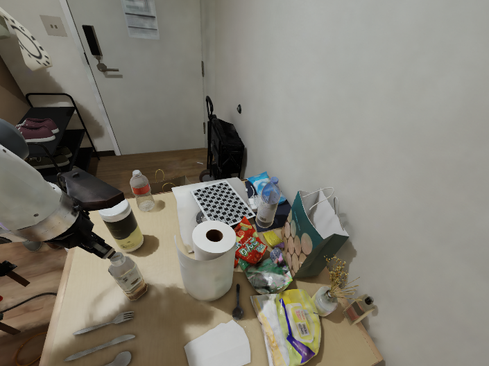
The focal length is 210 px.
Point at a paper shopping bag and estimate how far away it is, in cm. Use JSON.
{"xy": [304, 251], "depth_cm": 71.8}
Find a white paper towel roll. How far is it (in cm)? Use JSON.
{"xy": [218, 238], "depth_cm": 61.1}
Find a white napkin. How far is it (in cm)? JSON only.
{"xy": [224, 352], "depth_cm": 61.1}
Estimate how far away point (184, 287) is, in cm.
72.8
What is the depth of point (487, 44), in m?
0.363
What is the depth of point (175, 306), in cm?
68.3
